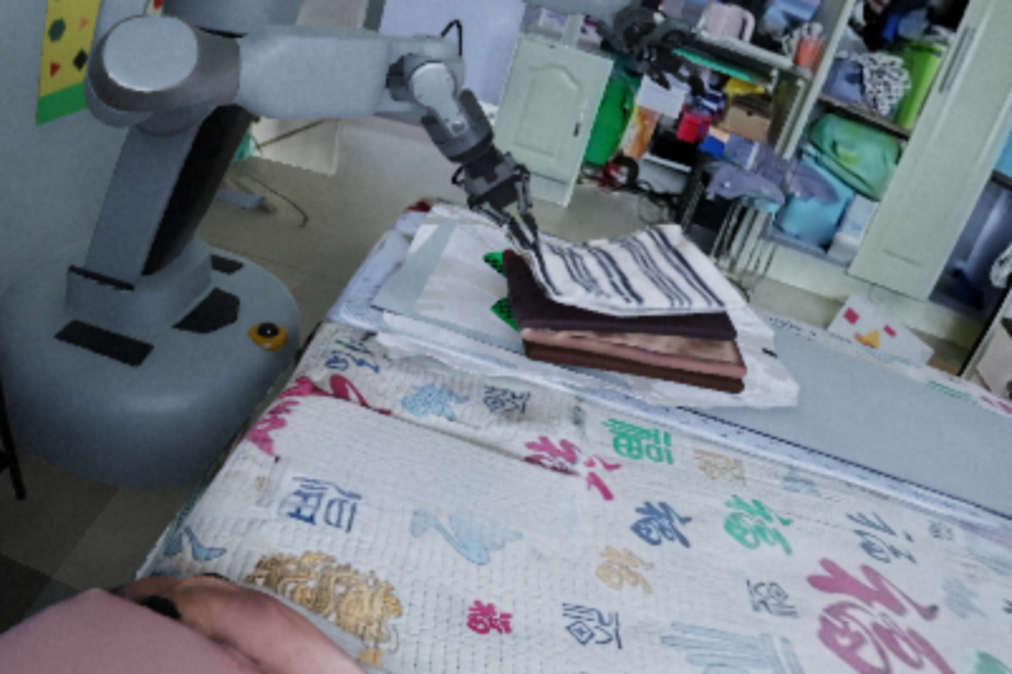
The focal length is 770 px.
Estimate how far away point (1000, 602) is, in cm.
95.9
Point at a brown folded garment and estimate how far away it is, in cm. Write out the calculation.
Pixel: (715, 372)
Edge pixels: (525, 349), (746, 368)
Apparent span = √((746 - 525)² + (368 - 349)²) = 222 px
Actual span ≈ 32.0 cm
Depth = focal length · actual span / apparent span = 770 · 32.0 / 222 = 111.0 cm
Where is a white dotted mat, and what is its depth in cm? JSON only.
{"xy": [839, 465], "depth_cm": 110.4}
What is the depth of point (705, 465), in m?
0.997
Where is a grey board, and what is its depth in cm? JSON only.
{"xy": [980, 448], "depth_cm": 133.4}
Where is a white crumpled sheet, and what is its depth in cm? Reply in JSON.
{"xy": [760, 349], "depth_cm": 132.6}
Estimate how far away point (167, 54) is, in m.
0.573
